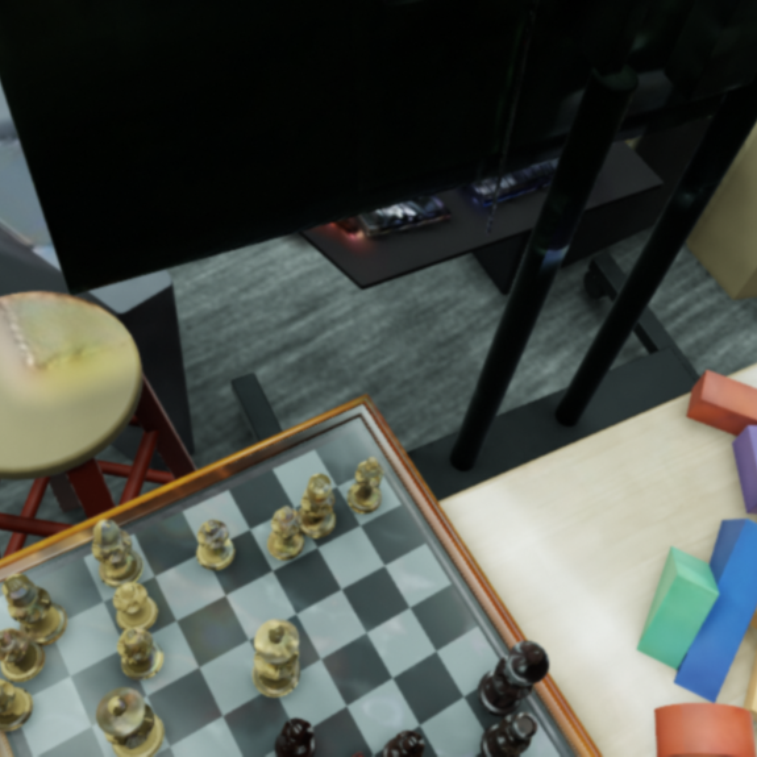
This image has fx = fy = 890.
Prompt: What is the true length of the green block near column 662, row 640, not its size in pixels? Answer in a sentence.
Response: I'd say 0.099 m.

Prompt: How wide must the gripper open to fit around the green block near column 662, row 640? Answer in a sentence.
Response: I'd estimate 0.046 m.

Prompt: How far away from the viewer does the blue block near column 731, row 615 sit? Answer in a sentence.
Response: It's roughly 0.733 m from the lens.

